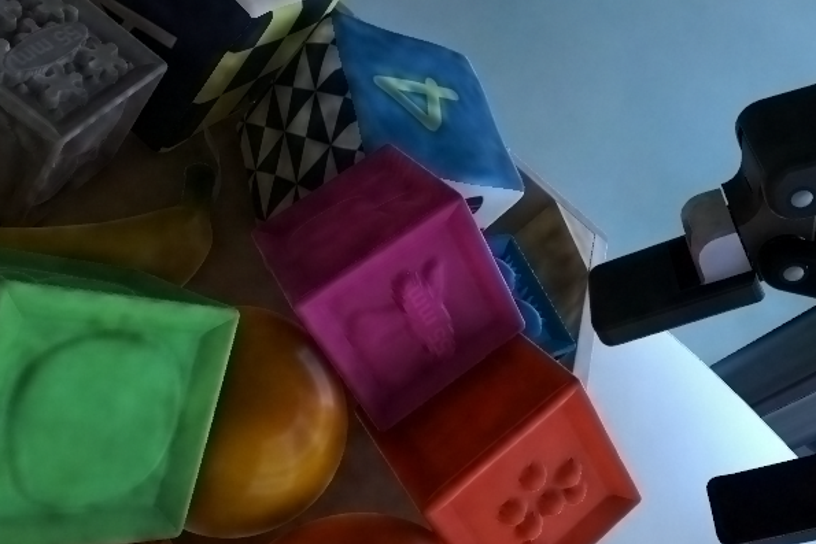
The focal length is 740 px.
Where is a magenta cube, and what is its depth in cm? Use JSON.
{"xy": [366, 230], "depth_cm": 21.1}
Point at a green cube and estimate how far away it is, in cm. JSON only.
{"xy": [18, 370], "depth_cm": 14.6}
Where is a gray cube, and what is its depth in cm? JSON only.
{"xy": [50, 73], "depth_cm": 21.6}
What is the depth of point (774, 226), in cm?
15.4
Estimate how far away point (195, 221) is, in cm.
24.9
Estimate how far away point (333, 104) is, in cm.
26.5
